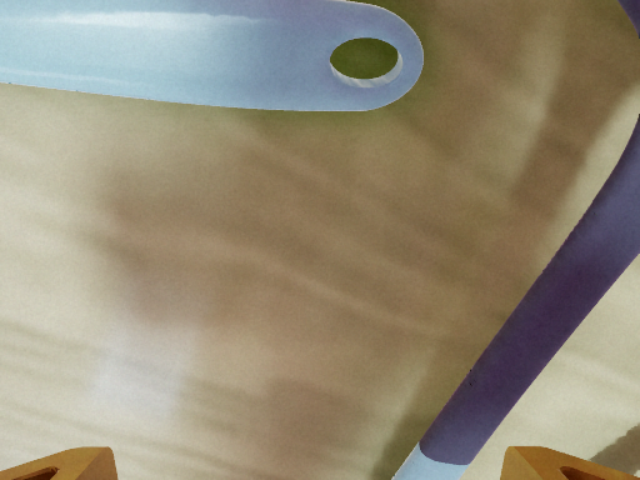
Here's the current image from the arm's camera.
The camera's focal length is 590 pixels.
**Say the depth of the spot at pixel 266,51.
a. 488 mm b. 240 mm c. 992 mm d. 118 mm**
d. 118 mm

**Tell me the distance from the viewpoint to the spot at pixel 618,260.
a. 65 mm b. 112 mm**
b. 112 mm

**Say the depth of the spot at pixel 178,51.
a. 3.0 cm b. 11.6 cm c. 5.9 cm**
b. 11.6 cm

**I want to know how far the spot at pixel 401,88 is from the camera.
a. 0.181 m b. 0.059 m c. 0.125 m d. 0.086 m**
c. 0.125 m

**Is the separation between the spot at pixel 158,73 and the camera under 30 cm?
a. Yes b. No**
a. Yes

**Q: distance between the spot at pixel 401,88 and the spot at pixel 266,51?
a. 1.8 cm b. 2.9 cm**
b. 2.9 cm

